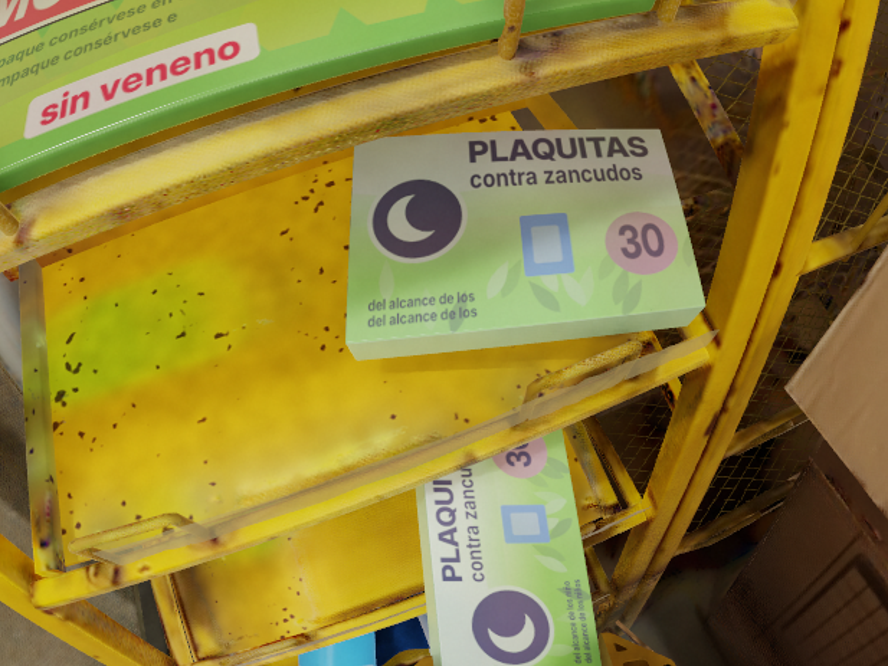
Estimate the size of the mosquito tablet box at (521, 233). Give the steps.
Physical size ~ 12.7 cm
Edge pixels: (348, 251), (684, 218)
Size in pixels = sqrt((684 - 348)**2 + (251 - 218)**2) = 338 px
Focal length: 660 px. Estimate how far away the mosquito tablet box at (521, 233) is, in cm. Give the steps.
Distance from the camera = focal length * physical size / size in pixels = 660 * 12.7 / 338 = 24.8 cm
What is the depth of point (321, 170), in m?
0.336
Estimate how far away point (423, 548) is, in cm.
28.7
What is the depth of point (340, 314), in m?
0.295
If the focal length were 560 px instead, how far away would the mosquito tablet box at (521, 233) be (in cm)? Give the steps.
Distance from the camera = focal length * physical size / size in pixels = 560 * 12.7 / 338 = 21.0 cm
